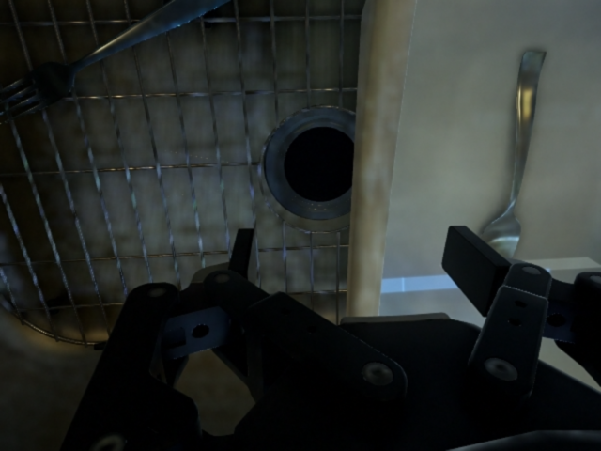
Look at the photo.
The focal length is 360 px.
Along the camera's viewing axis, the metal sink grid near <49, 305> is 36.2 centimeters out.
Going straight from the fork near <177, 13> to the metal sink grid near <49, 305> covers 30.3 centimeters.
Comparing how far the fork near <177, 13> and the point at <345, 137> are from the camera, the farther is the point at <345, 137>.
How much farther the point at <378, 288> is than the point at <567, 312> from the camera: 4.9 centimeters.
Of the point at <131, 10> and the point at <456, 414>, the lower depth value goes to the point at <456, 414>.
In camera coordinates, the point at <307, 266> has a depth of 39.7 centimeters.
The camera sees the point at <24, 129> at a depth of 31.5 centimeters.
